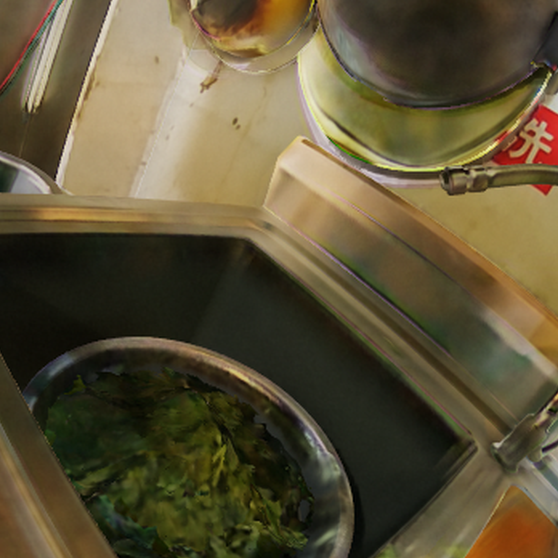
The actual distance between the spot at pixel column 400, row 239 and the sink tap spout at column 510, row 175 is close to 0.293 m.
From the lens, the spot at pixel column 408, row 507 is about 0.529 m away.
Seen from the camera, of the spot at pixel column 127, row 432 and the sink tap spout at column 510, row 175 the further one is the spot at pixel column 127, row 432.
